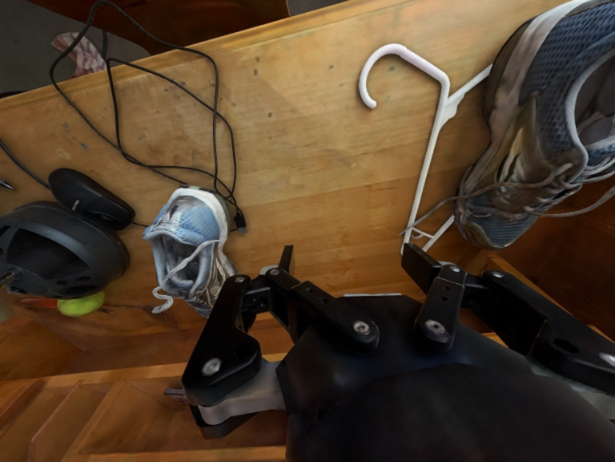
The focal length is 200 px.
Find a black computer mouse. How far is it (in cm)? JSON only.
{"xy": [61, 183], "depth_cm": 26.4}
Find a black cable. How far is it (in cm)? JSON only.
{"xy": [239, 224], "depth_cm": 32.0}
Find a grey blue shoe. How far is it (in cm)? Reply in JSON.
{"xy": [191, 266], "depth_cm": 36.1}
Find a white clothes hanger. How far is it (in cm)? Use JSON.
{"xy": [443, 115], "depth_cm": 23.9}
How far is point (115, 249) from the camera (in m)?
0.338
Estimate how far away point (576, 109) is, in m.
0.205
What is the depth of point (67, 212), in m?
0.303
